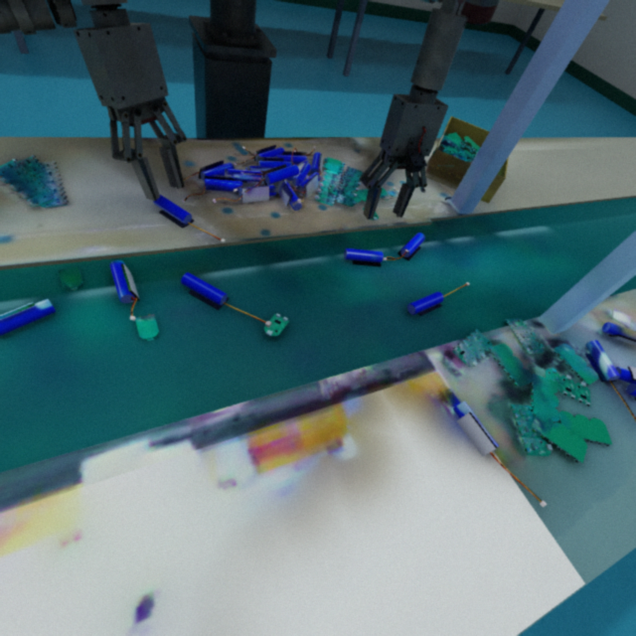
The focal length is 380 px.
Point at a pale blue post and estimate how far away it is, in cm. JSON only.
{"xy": [492, 152], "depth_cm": 72.6}
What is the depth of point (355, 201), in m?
0.76
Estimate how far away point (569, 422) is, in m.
0.54
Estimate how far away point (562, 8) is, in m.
0.57
